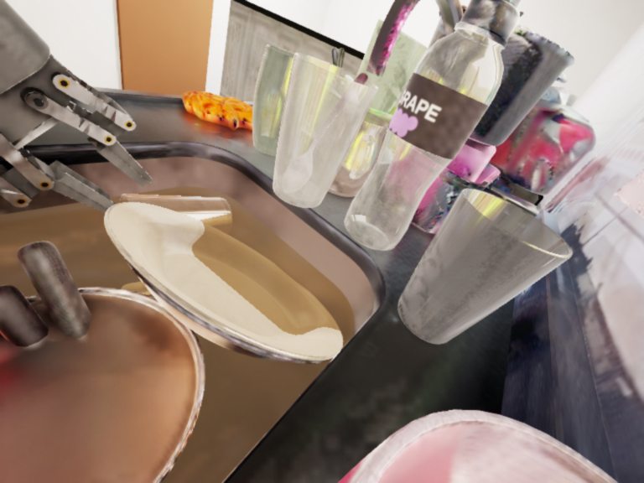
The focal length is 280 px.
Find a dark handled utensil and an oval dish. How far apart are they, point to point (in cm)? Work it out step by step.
Dark handled utensil: pixel (43, 255), depth: about 15.7 cm
Oval dish: pixel (158, 253), depth: about 23.4 cm
Difference across the image: about 1.9 cm
Depth difference = 23.4 - 15.7 = 7.7 cm
Straight-line distance = sqrt(difference across the image^2 + depth difference^2) = sqrt(1.9^2 + 7.7^2) = 7.9 cm
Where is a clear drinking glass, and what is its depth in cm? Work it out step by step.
Pixel: (314, 159)
Edge pixels: (279, 197), (338, 66)
Size in pixels = sqrt((338 - 279)^2 + (197 - 66)^2) = 144 px
Real size: about 14.9 cm
Depth = focal length * real size / size in pixels = 280 * 14.9 / 144 = 29.0 cm
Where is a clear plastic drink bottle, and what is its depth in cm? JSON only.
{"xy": [435, 131], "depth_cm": 21.6}
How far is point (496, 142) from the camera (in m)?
0.307
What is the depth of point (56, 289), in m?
0.158
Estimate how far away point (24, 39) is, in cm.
15.9
